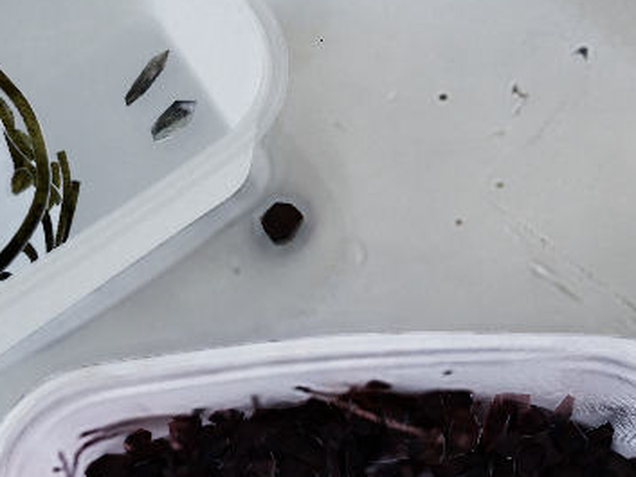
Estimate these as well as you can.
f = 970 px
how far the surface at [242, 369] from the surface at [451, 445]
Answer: 7.2 centimetres
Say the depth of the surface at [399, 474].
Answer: 28.8 centimetres
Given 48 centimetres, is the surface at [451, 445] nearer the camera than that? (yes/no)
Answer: yes
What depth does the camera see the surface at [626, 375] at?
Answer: 26.0 centimetres
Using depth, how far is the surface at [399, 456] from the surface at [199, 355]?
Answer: 6.9 centimetres
